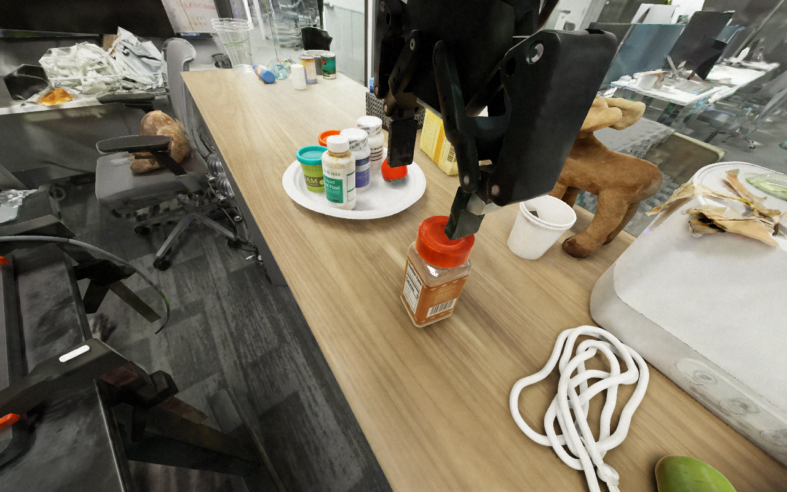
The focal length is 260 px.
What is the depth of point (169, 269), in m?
1.547
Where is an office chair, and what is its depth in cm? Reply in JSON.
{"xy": [113, 176], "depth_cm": 128.6}
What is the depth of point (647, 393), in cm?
23.2
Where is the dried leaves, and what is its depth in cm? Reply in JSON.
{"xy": [761, 214], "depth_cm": 17.2}
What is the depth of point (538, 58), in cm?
8.1
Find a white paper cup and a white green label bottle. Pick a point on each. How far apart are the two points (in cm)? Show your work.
White paper cup: at (530, 243), depth ≈ 31.7 cm
White green label bottle: at (341, 187), depth ≈ 34.0 cm
Difference in the image plane ≈ 24.6 cm
Depth difference = 34.0 - 31.7 = 2.3 cm
Distance = √(difference in the image plane² + depth difference²) = √(24.6² + 2.3²) = 24.7 cm
